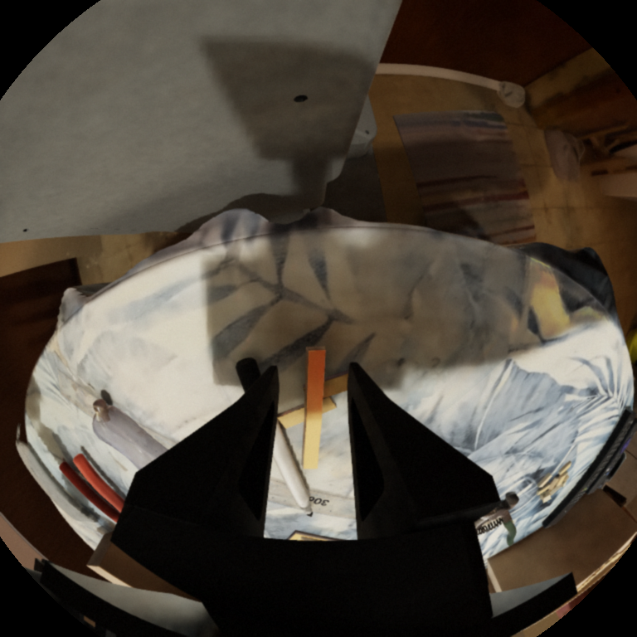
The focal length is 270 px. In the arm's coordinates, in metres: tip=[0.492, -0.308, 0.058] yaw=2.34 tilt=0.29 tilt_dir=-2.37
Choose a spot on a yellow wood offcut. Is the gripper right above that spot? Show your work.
Yellow wood offcut: pixel (287, 421)
Going straight down, the gripper lands at: (313, 357)
Error right in the picture ≈ -0.016 m
Error up in the picture ≈ -0.046 m
Picture right, in the arm's axes = (cos(yaw), sin(yaw)) = (cos(2.34), sin(2.34)) = (-0.696, 0.718)
Picture up, in the arm's axes = (-sin(yaw), cos(yaw)) = (-0.718, -0.696)
Move = error right · picture right + error up · picture up = -0.016 · (-0.696, 0.718) + (-0.046) · (-0.718, -0.696) = (0.044, 0.021) m
New position = tip + move = (0.492, -0.308) + (0.044, 0.021) = (0.536, -0.287) m
Distance to move = √(0.044² + 0.021²) = 0.049 m
Lined up (within 0.02 m)? 0.049 ≥ 0.02, so no
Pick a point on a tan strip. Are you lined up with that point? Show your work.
Tan strip: pixel (316, 401)
Going straight down, the gripper lands at: (313, 357)
Error right in the picture ≈ 0.001 m
Error up in the picture ≈ -0.028 m
Picture right, in the arm's axes = (cos(yaw), sin(yaw)) = (cos(2.34), sin(2.34)) = (-0.696, 0.718)
Picture up, in the arm's axes = (-sin(yaw), cos(yaw)) = (-0.718, -0.696)
Move = error right · picture right + error up · picture up = 0.001 · (-0.696, 0.718) + (-0.028) · (-0.718, -0.696) = (0.019, 0.020) m
New position = tip + move = (0.492, -0.308) + (0.019, 0.020) = (0.511, -0.288) m
Distance to move = √(0.019² + 0.020²) = 0.028 m
Lined up (within 0.02 m)? 0.028 ≥ 0.02, so no
